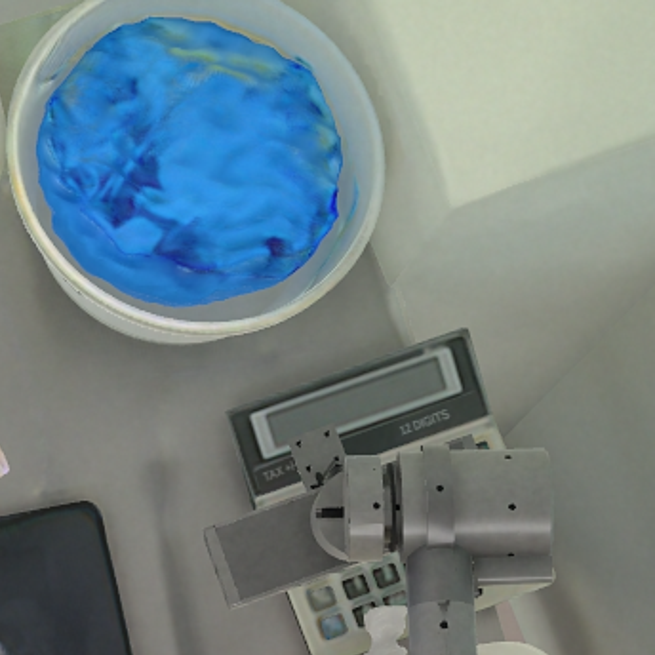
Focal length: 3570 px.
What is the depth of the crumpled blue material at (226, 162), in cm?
200.8
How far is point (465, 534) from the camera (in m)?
1.692
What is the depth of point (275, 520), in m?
1.852
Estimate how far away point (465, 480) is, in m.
1.692
